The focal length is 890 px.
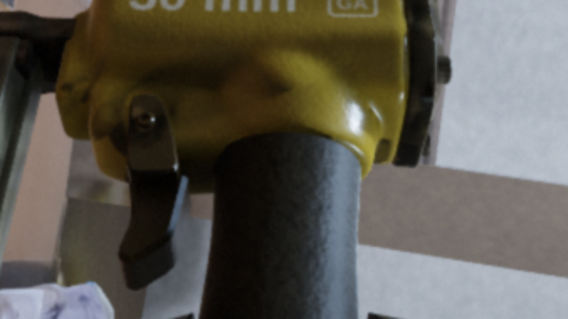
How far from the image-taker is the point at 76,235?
50.16 inches

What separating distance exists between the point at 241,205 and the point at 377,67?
0.055 meters

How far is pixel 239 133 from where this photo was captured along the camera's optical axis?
23.9 centimetres

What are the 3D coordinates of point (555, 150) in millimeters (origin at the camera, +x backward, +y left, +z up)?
(-1736, -514, 19)

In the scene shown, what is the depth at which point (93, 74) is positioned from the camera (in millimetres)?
251

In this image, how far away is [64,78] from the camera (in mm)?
250

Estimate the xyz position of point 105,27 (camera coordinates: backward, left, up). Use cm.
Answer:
(-25.0, 5.1, 3.8)

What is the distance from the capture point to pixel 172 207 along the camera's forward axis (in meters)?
0.230

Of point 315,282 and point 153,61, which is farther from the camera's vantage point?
point 153,61

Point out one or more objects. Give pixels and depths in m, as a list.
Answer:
- yellow black nail gun (209, 86): 0.248 m

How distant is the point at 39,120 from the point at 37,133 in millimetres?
15

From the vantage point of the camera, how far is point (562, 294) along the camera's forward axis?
1.710m

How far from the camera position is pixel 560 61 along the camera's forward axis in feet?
5.744

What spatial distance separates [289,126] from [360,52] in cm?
3.0

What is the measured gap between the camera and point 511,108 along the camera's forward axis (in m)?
1.750

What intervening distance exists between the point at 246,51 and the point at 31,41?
0.067 metres
